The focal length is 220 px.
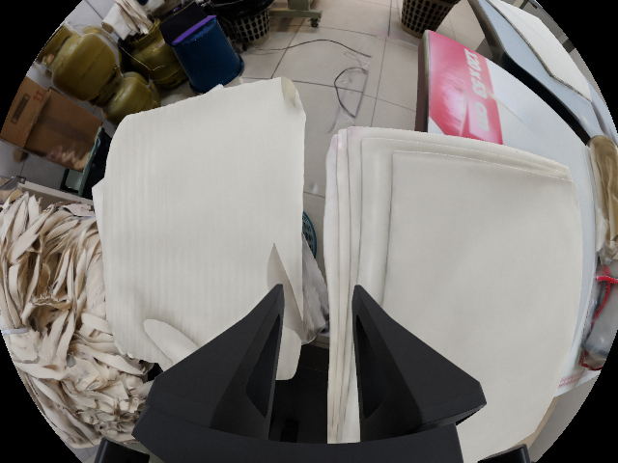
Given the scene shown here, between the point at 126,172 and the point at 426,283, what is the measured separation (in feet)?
1.527

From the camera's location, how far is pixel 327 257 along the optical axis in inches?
7.06

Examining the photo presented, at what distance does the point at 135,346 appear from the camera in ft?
0.922

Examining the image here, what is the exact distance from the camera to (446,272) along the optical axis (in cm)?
15.9

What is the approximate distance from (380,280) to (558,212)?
27.8 centimetres

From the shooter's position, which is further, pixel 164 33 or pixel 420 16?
pixel 420 16

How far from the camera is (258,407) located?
0.233 feet

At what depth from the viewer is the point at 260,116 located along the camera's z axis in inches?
11.09

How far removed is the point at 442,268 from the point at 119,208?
47.5 cm

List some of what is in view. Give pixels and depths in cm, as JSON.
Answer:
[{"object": "olive gas cylinder", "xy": [103, 86], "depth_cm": 59.2}, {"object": "large brown cardboard box", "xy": [75, 146], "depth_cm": 57.4}]

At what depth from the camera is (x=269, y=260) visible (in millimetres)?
281

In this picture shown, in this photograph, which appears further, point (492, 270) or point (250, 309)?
point (250, 309)

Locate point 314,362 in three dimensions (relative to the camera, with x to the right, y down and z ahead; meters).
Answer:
(0.019, 0.469, 0.707)

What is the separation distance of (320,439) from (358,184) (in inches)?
38.40

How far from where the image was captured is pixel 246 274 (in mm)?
283

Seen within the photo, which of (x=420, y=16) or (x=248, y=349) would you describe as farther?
(x=420, y=16)

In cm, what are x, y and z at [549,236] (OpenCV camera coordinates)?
(29.1, 0.6, 15.6)

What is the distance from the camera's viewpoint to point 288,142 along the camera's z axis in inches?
11.02
